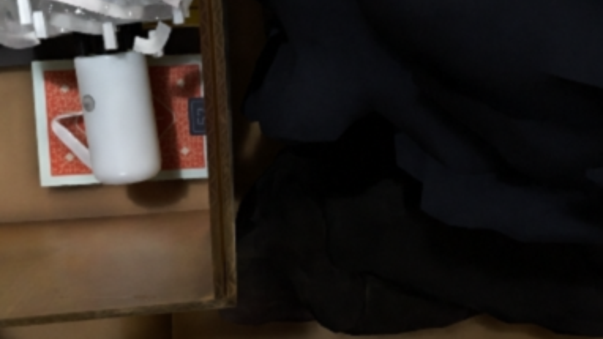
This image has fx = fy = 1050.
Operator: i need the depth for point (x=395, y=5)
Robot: 0.271 m
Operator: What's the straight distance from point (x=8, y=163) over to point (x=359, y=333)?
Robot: 0.208 m
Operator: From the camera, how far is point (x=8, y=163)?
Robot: 0.573 m
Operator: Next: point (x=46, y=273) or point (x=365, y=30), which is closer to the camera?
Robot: point (x=365, y=30)
